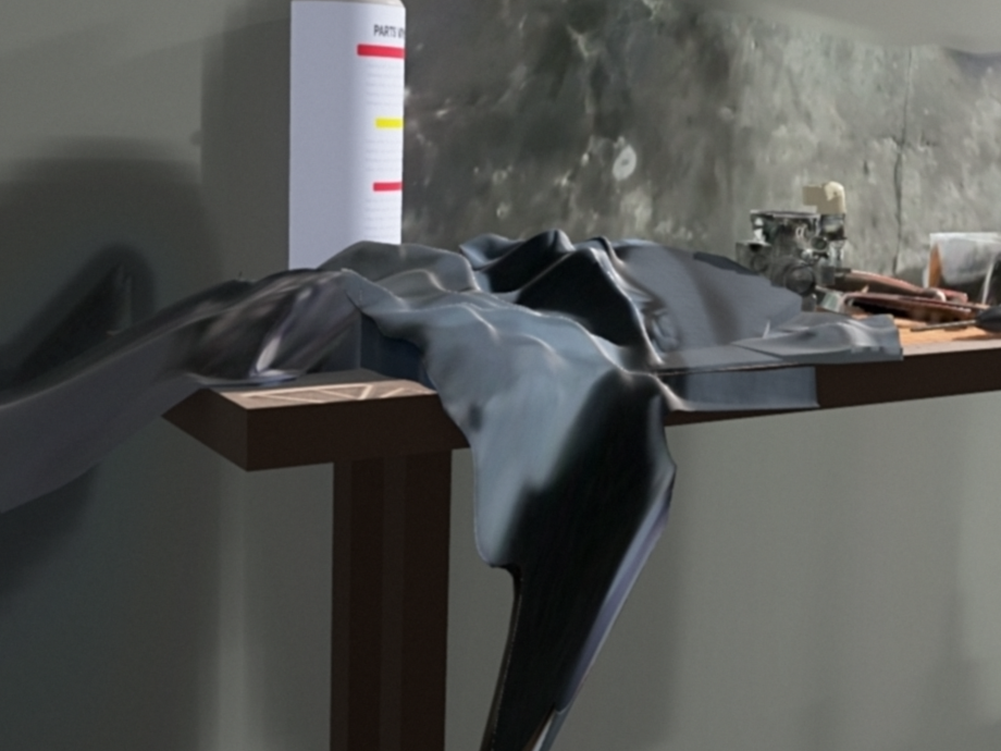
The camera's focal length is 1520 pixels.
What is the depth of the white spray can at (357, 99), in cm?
89.6
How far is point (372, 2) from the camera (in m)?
0.89
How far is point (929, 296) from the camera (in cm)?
115.2
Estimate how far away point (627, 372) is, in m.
0.81
